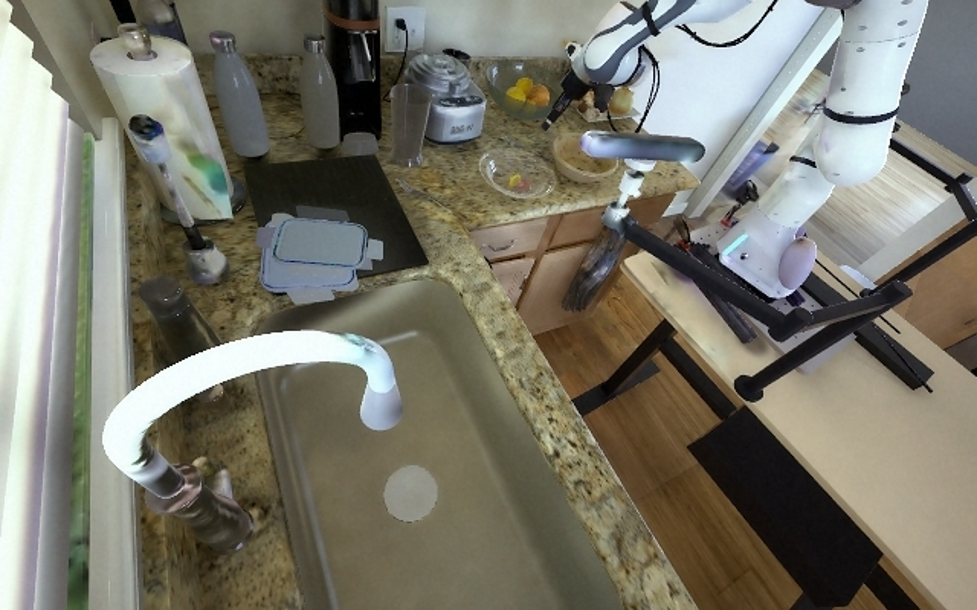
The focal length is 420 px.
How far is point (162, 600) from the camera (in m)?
0.442
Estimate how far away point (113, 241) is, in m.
0.581
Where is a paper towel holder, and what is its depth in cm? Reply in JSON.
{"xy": [135, 41], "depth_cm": 66.7}
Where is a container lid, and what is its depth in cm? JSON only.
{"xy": [327, 238], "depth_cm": 89.8}
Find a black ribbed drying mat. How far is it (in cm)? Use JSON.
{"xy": [272, 189], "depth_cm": 96.6}
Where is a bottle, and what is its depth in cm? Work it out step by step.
Position in the image: (232, 98)
Opposite edges: (218, 102), (257, 93)
Apparent size = √((257 - 218)² + (102 - 93)²) = 40 px
True size ≈ 8.3 cm
Depth = focal length × true size / apparent size = 420 × 8.3 / 40 = 87.2 cm
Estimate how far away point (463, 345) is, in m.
0.974
